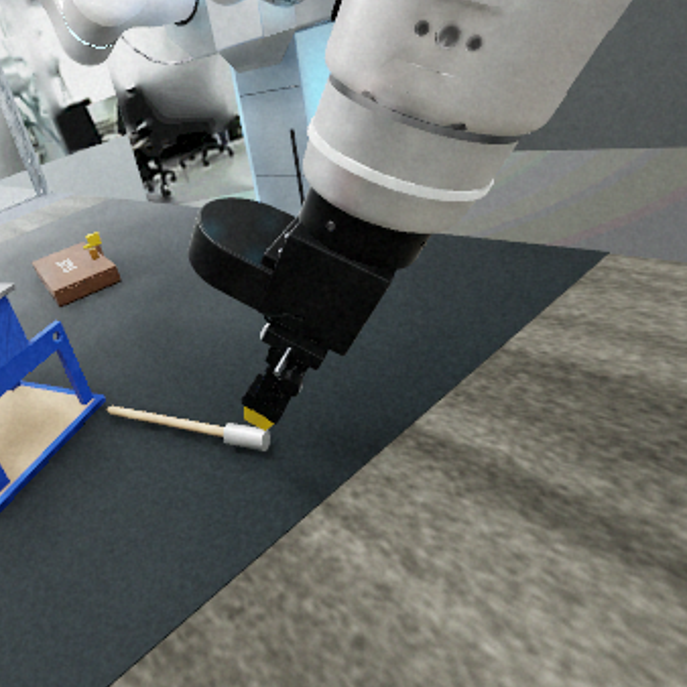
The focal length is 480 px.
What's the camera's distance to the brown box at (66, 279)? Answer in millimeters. 691 mm
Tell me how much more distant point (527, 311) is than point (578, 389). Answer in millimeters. 95 mm
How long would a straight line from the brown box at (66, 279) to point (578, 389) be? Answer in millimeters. 679 mm
